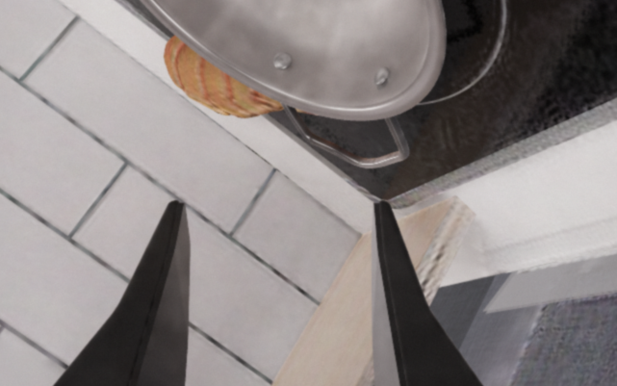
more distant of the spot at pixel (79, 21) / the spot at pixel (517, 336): The spot at pixel (517, 336)
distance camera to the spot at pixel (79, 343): 11.8 inches
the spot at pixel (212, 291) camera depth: 12.8 inches
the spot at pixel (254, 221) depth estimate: 13.3 inches
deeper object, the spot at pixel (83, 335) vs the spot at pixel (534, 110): The spot at pixel (83, 335)
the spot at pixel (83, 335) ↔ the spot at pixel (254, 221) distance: 3.1 inches
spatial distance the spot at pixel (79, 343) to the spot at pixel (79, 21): 4.9 inches
